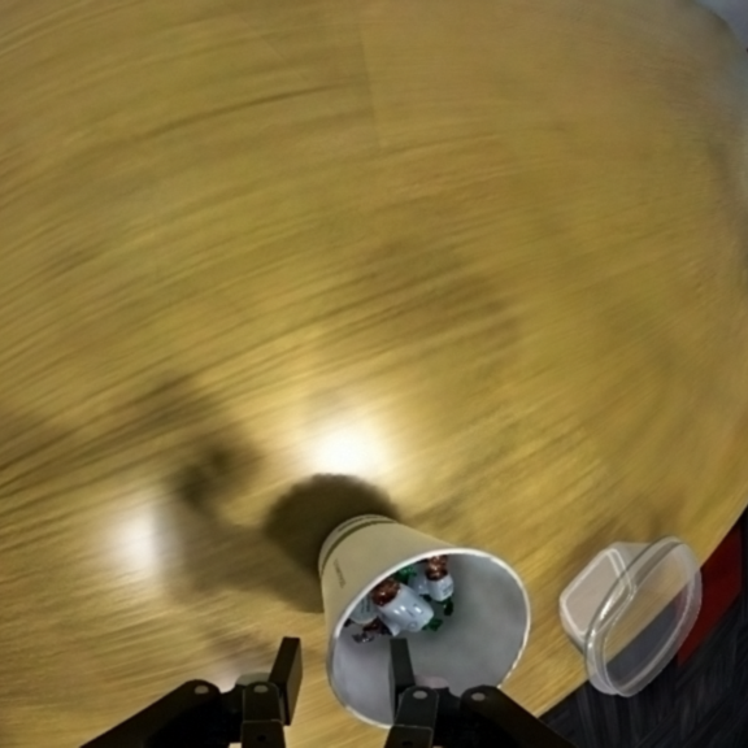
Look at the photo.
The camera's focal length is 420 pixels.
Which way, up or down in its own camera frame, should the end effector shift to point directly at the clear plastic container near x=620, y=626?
Go down to aim at the clear plastic container near x=620, y=626.
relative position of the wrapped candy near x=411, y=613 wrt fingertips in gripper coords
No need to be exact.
3 centimetres right, 0 centimetres up and 3 centimetres forward to reach the wrapped candy near x=411, y=613.
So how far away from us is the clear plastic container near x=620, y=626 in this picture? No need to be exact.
The depth is 27 centimetres.
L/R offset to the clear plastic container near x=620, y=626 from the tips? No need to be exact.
Just about 23 centimetres right.
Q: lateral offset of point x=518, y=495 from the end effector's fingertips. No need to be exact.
Probably 12 centimetres right.
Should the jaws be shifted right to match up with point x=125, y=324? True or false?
false
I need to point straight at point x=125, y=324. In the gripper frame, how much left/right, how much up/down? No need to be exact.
The sideways and vertical offset from the gripper's axis to point x=125, y=324 is 13 centimetres left and 16 centimetres up.
